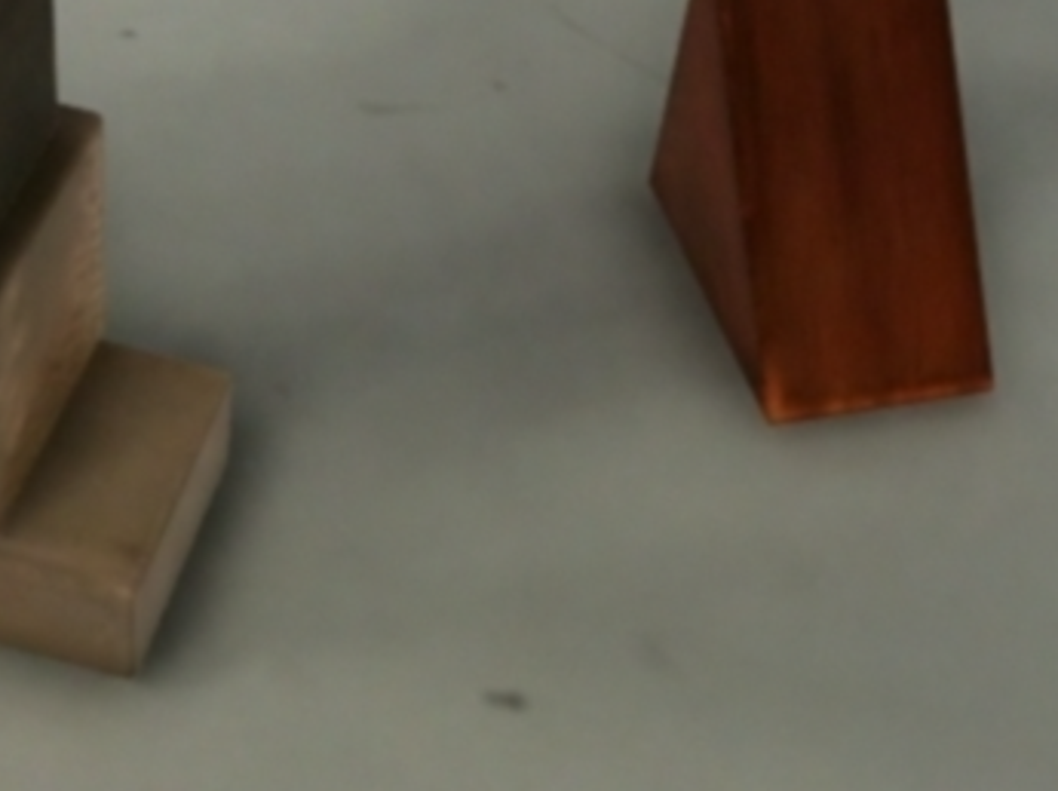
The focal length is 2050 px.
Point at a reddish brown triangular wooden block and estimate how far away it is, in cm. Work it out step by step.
Pixel: (783, 56)
Edge pixels: (647, 181), (965, 143)
Size in pixels = sqrt((965 - 647)**2 + (181 - 143)**2) = 320 px
Real size ~ 4.0 cm
Distance from the camera = focal length * real size / size in pixels = 2050 * 4.0 / 320 = 25.6 cm
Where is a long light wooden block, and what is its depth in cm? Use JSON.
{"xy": [53, 565], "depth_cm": 19.5}
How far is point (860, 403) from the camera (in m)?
0.240
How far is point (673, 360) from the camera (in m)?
0.244
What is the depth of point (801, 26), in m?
0.239
